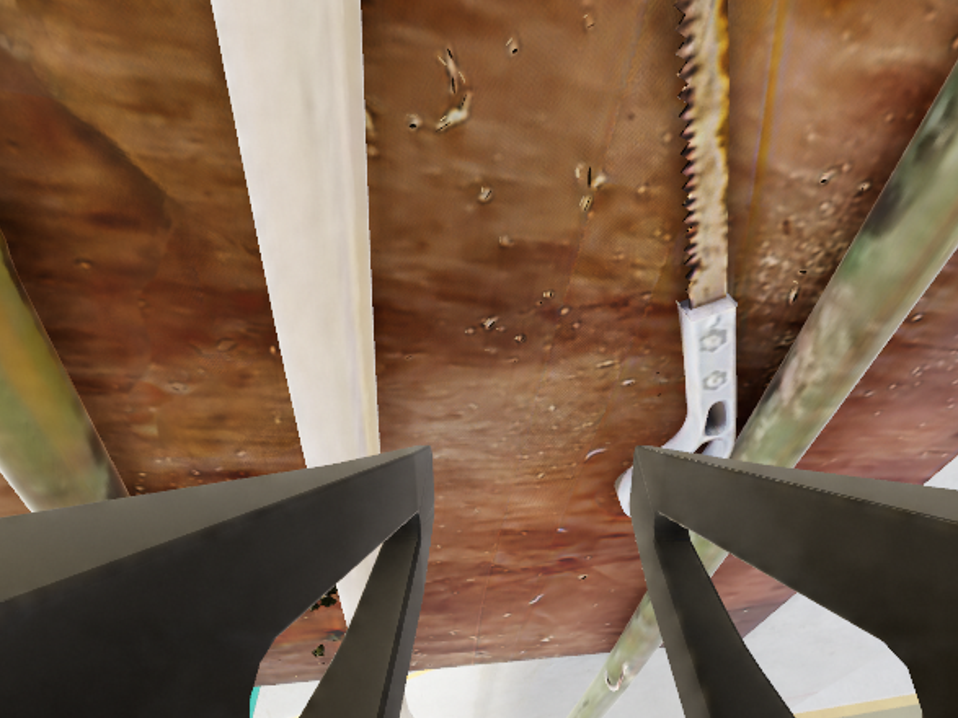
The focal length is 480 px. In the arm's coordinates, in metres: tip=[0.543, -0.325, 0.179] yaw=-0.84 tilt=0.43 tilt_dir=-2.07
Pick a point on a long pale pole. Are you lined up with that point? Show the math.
Long pale pole: pixel (296, 186)
Spot straight below the gripper: (481, 266)
Error right in the picture: about -0.042 m
Error up in the picture: about 0.040 m
Picture right, in the arm's axes = (cos(yaw), sin(yaw)) = (cos(-0.84), sin(-0.84)) = (0.667, -0.745)
Picture up, in the arm's axes = (-sin(yaw), cos(yaw)) = (0.745, 0.667)
Move = error right * picture right + error up * picture up = -0.042 * (0.667, -0.745) + 0.040 * (0.745, 0.667) = (0.002, 0.058) m
Target = tip + move = (0.543, -0.325) + (0.002, 0.058) = (0.545, -0.267) m
Distance to move = sqrt(0.002^2 + 0.058^2) = 0.058 m
Lined up (within 0.02 m)? 0.058 >= 0.02, so no
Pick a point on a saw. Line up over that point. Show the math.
Saw: pixel (704, 150)
Spot straight below the gripper: (481, 266)
Error right in the picture: about 0.065 m
Error up in the picture: about 0.034 m
Picture right, in the arm's axes = (cos(yaw), sin(yaw)) = (cos(-0.84), sin(-0.84)) = (0.667, -0.745)
Picture up, in the arm's axes = (-sin(yaw), cos(yaw)) = (0.745, 0.667)
Move = error right * picture right + error up * picture up = 0.065 * (0.667, -0.745) + 0.034 * (0.745, 0.667) = (0.069, -0.026) m
Target = tip + move = (0.543, -0.325) + (0.069, -0.026) = (0.612, -0.351) m
Distance to move = sqrt(0.069^2 + (-0.026)^2) = 0.074 m
Lined up to begin with (within 0.02 m)? 0.074 >= 0.02, so no
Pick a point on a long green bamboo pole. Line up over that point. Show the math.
Long green bamboo pole: pixel (927, 185)
Spot straight below the gripper: (481, 266)
Error right in the picture: about 0.129 m
Error up in the picture: about 0.027 m
Picture right, in the arm's axes = (cos(yaw), sin(yaw)) = (cos(-0.84), sin(-0.84)) = (0.667, -0.745)
Picture up, in the arm's axes = (-sin(yaw), cos(yaw)) = (0.745, 0.667)
Move = error right * picture right + error up * picture up = 0.129 * (0.667, -0.745) + 0.027 * (0.745, 0.667) = (0.106, -0.078) m
Target = tip + move = (0.543, -0.325) + (0.106, -0.078) = (0.649, -0.403) m
Distance to move = sqrt(0.106^2 + (-0.078)^2) = 0.132 m
Lined up to begin with (within 0.02 m)? 0.132 >= 0.02, so no
